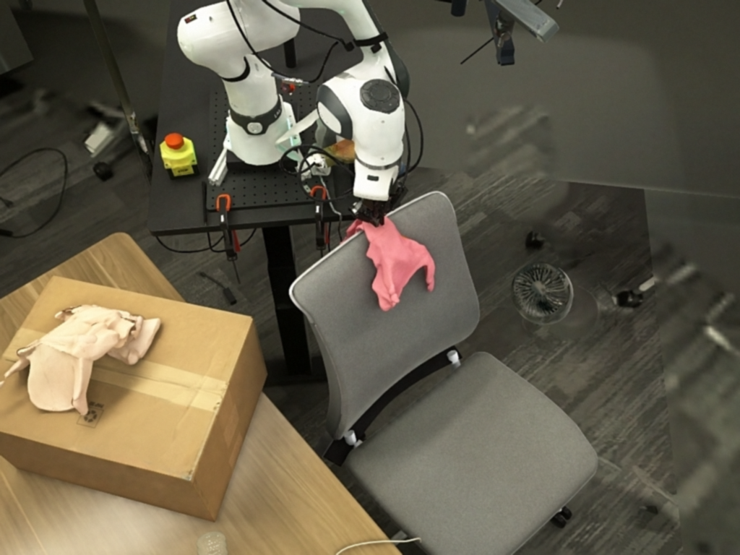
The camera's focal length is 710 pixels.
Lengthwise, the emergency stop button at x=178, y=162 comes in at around 0.11 metres.
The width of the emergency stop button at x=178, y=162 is 0.08 metres.
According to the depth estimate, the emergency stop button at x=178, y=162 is 1.70 metres from the camera.
